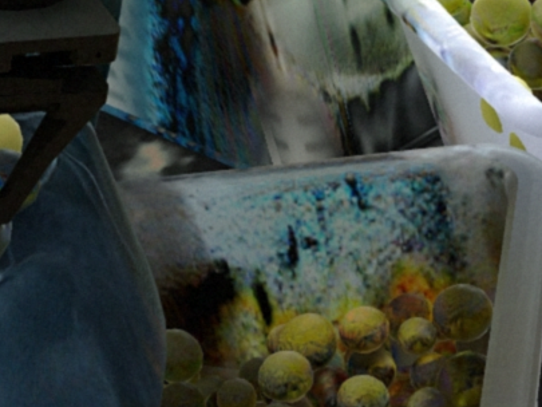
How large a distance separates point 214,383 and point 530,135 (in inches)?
8.46

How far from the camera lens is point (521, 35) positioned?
1.54 metres

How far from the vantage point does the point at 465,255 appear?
1.37 meters

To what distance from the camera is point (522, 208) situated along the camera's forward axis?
1.30m

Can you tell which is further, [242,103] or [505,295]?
[242,103]

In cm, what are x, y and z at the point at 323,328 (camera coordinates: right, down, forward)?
(2.6, 6.3, 136.4)

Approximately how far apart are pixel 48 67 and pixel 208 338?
1.290 feet

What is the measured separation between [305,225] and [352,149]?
390 mm

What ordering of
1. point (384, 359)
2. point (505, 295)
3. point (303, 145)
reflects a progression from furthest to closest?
point (303, 145)
point (384, 359)
point (505, 295)

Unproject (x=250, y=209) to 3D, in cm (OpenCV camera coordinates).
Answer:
(-1.0, 0.3, 138.2)

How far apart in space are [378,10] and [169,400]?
472 mm

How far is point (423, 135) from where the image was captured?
5.921 ft

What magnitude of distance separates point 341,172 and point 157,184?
3.95 inches

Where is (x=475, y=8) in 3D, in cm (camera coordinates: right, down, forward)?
(11.8, -11.2, 154.1)

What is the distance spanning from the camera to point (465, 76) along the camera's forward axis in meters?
1.43

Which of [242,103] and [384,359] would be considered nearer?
[384,359]

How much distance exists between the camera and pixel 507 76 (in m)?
1.41

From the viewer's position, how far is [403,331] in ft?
4.43

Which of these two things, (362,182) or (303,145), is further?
(303,145)

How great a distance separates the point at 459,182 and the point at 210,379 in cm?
16.8

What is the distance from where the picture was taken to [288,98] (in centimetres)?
173.7

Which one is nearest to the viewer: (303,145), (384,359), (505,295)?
(505,295)

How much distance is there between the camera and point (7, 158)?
1.15 metres
